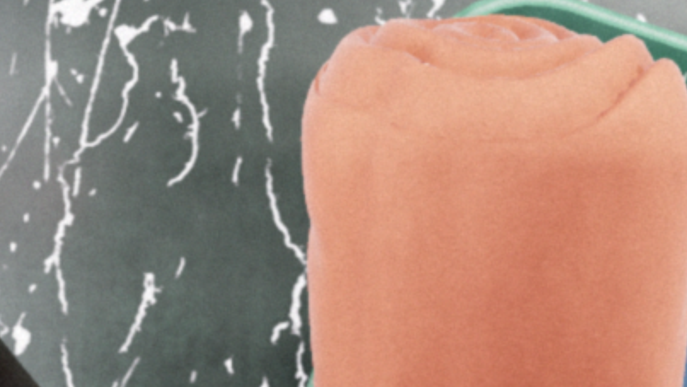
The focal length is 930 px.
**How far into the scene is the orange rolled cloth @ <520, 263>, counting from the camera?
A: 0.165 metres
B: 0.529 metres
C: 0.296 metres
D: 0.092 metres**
D

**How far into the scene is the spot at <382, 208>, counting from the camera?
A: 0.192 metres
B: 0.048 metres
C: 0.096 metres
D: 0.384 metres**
C

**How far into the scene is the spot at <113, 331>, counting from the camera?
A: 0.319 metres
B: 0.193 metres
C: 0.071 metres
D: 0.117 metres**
A

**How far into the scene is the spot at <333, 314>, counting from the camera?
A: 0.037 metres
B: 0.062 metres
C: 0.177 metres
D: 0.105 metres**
D

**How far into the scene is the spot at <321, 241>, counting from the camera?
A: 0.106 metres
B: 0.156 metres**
A

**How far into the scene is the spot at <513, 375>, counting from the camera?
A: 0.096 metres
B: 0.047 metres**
A

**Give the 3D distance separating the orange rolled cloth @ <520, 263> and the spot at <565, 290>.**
0.006 metres

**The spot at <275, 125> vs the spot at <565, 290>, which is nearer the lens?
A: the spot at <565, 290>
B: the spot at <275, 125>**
A

